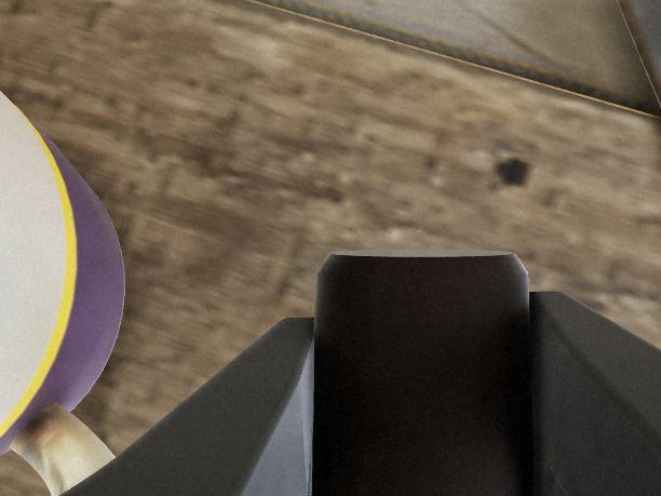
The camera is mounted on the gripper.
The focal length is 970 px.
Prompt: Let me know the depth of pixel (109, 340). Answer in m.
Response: 0.183

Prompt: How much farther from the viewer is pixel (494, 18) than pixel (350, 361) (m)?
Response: 0.138

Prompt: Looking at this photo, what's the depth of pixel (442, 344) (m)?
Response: 0.065

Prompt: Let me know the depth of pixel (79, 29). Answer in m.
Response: 0.205

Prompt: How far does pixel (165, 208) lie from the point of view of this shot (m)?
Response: 0.195

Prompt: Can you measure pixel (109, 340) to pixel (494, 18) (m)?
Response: 0.102

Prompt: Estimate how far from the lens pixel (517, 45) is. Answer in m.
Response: 0.203

